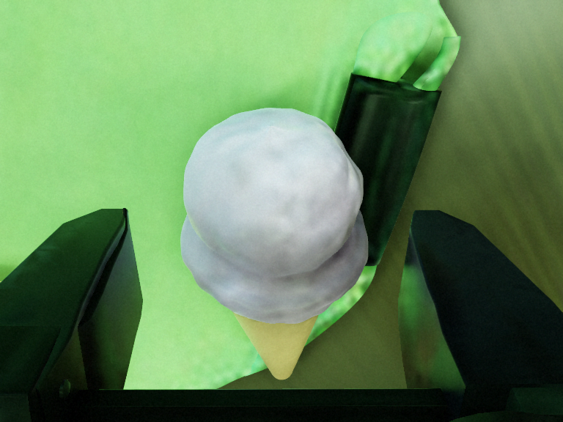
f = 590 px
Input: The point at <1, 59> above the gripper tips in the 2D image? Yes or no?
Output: yes
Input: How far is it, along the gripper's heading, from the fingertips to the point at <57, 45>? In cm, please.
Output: about 3.0 cm
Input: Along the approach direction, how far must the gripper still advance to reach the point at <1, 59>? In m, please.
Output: about 0.030 m
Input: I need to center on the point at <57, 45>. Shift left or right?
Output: left
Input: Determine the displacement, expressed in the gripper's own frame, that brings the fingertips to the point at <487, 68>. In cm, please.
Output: 4.8 cm right / 3.1 cm up / 3.2 cm forward
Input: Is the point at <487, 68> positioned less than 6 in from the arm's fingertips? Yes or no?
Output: yes
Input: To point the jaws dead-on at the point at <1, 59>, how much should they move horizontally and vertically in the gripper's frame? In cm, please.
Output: 6.0 cm left / 3.4 cm up
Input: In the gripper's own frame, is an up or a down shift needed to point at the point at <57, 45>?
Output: up
